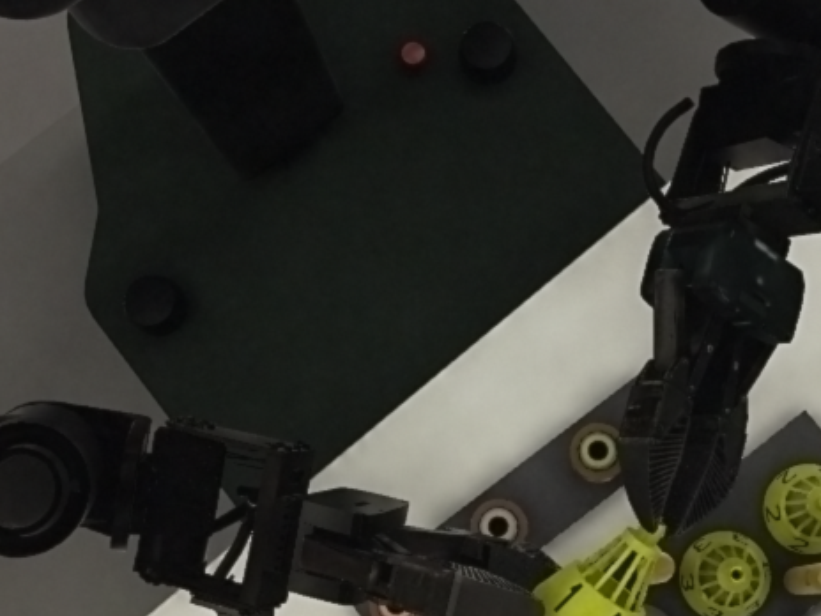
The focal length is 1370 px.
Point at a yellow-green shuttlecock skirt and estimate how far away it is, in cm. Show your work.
Location: (579, 602)
Opposite edges: (555, 573), (645, 596)
Apparent size = √((645 − 555)² + (596 − 573)²) = 93 px
Actual size ≈ 5.1 cm
Depth = focal length × actual size / apparent size = 1370 × 5.1 / 93 = 75.1 cm
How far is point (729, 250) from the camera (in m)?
0.76
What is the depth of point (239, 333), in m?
1.54
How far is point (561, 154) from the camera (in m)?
1.56
